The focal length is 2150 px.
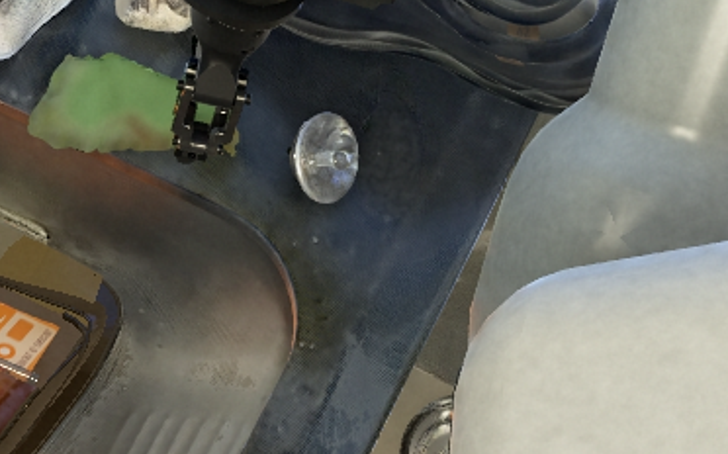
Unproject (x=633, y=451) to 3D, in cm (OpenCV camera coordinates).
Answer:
(6.5, 5.4, 51.8)

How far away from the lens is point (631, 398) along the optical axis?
1.720 ft

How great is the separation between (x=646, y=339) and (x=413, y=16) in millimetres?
854

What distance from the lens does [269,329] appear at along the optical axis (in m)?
1.44

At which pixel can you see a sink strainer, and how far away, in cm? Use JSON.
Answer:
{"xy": [329, 153], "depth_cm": 137.6}

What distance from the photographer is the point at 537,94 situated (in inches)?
54.64

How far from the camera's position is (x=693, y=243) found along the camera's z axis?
86.9cm

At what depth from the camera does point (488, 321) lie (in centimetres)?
57.3

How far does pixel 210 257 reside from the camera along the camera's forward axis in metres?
1.47

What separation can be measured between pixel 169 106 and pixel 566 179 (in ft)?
1.78

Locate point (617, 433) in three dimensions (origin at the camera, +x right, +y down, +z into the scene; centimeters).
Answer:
(6.2, 5.0, 52.3)

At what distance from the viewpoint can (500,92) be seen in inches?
55.41

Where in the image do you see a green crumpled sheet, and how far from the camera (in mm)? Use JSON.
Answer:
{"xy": [79, 89], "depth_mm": 1375}

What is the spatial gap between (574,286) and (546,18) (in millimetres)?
762

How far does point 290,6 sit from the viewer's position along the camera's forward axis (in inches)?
47.43
